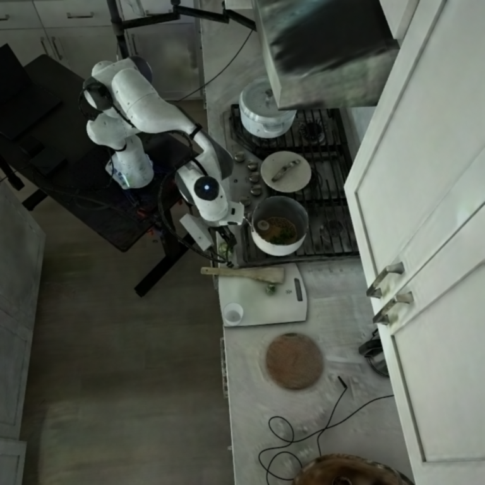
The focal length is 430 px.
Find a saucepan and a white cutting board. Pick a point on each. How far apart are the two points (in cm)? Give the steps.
Saucepan: at (274, 208), depth ≈ 161.9 cm
White cutting board: at (263, 311), depth ≈ 151.3 cm
Offset in the image plane ≈ 37.0 cm
Depth offset = 161.9 - 151.3 = 10.6 cm
Straight-line distance = √(offset in the image plane² + depth offset²) = √(37.0² + 10.6²) = 38.5 cm
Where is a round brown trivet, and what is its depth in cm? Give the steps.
Location: (290, 372)
Edge pixels: (273, 341), (314, 381)
Size in the image = √((314 - 273)² + (381 - 341)²) = 57 px
Real size ≈ 18.5 cm
Distance = focal length × real size / size in the image = 430 × 18.5 / 57 = 139.6 cm
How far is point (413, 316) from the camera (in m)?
0.779
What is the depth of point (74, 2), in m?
2.415
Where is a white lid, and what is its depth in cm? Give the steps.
Location: (286, 171)
Edge pixels: (260, 171), (311, 171)
Size in the image = 311 - 260 = 51 px
Real size ≈ 20.2 cm
Distance = focal length × real size / size in the image = 430 × 20.2 / 51 = 170.3 cm
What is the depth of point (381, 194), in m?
0.908
